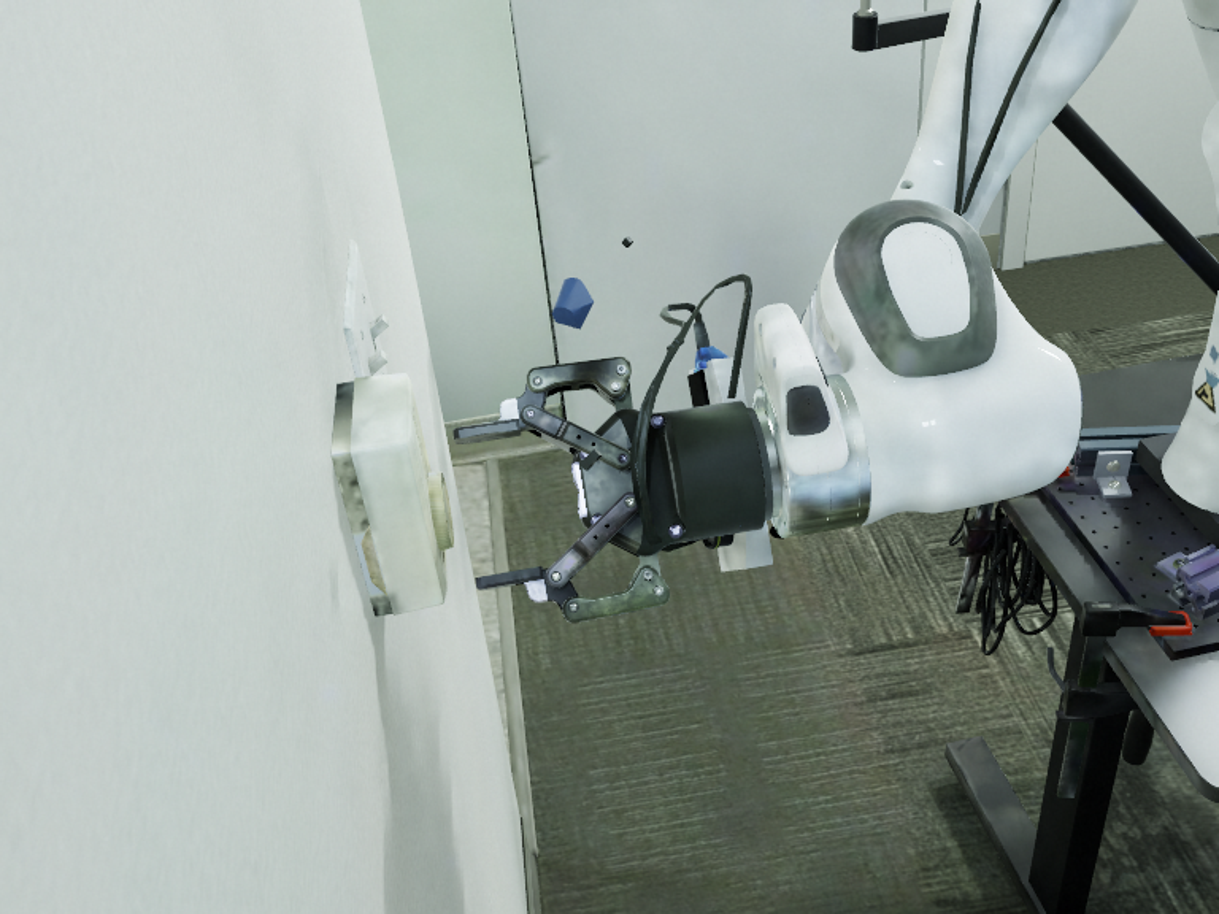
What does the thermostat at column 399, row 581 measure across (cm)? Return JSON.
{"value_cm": 4.6}

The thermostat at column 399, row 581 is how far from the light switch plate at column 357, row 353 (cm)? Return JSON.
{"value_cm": 15.6}

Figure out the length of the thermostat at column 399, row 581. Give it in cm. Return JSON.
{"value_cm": 13.2}

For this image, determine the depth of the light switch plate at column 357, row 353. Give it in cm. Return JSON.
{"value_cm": 77.7}

